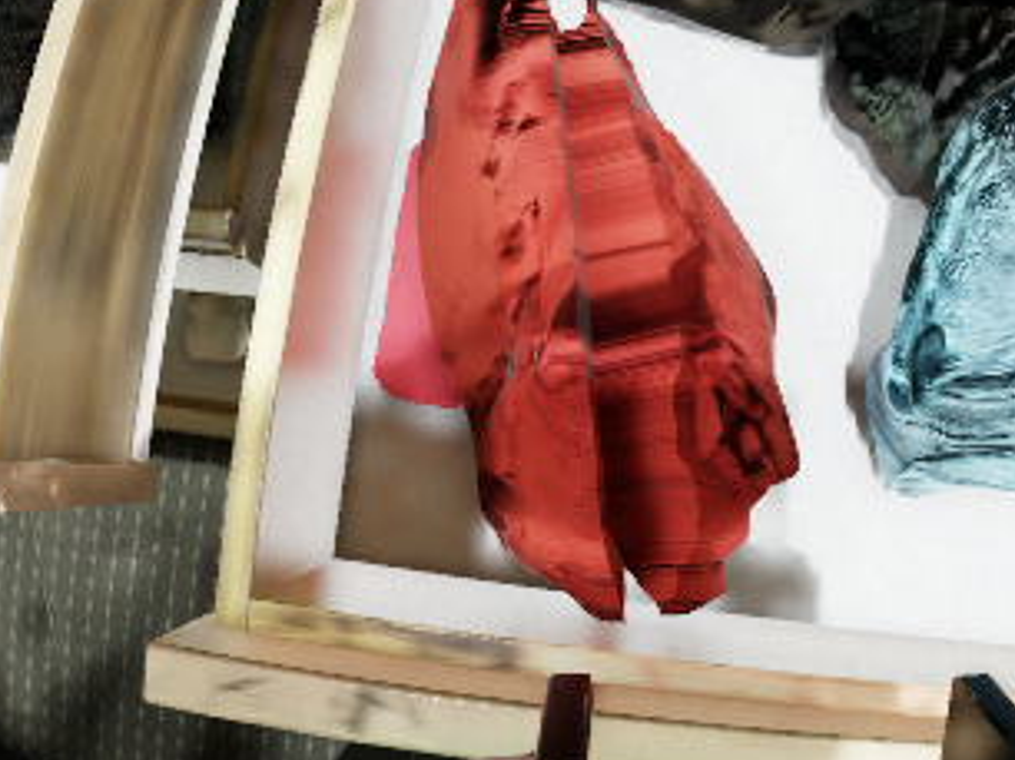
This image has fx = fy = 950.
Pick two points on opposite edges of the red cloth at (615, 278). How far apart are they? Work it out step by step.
True span ≈ 14.7 cm
Edge pixels: (431, 330), (749, 242)
Span in the image = sqrt((749 - 431)^2 + (330 - 242)^2) = 330 px
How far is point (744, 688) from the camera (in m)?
0.31
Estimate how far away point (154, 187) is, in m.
0.41
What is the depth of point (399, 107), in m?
0.42
